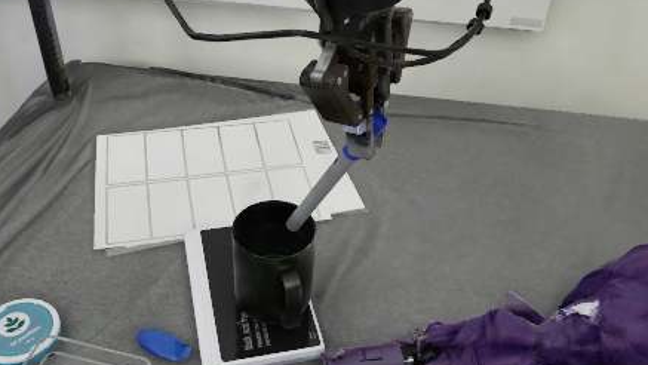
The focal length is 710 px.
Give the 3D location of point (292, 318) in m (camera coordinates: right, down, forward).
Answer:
(-0.029, 0.128, 0.671)

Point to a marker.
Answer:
[328,183]

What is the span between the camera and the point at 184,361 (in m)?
0.71

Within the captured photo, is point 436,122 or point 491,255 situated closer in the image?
point 491,255

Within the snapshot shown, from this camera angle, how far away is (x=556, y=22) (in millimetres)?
993

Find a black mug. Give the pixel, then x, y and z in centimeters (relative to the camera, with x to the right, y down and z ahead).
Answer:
(260,284), at (-6.1, 9.6, 67.6)

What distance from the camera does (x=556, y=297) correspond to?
31.33 inches

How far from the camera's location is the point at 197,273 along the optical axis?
774mm

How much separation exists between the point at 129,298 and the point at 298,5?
48.6 cm

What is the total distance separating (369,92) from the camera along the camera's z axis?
0.52m

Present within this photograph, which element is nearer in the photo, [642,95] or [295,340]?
[295,340]

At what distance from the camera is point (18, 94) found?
3.847ft

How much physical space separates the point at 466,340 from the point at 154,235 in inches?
14.81

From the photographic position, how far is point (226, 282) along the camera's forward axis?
0.76 m

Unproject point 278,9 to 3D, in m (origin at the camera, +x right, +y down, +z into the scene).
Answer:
(-0.067, -0.250, 1.024)

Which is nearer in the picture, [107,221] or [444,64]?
[107,221]

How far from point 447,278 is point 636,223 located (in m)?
0.28

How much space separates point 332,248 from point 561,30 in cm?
46.5

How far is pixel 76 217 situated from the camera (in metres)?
0.85
